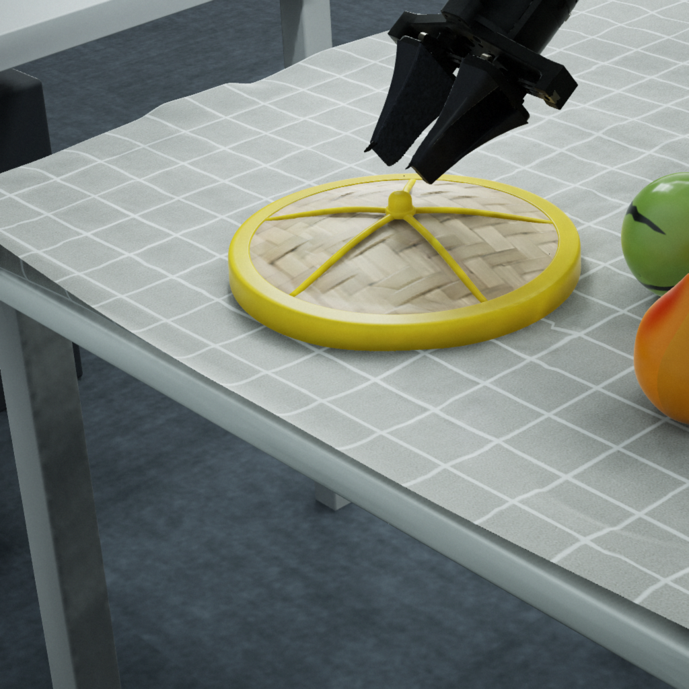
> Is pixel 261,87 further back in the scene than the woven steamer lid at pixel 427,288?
yes
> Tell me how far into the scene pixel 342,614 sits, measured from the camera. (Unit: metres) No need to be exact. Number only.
2.0
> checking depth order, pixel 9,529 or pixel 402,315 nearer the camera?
pixel 402,315
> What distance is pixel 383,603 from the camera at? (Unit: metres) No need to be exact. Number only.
2.0
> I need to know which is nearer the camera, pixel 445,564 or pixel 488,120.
pixel 488,120
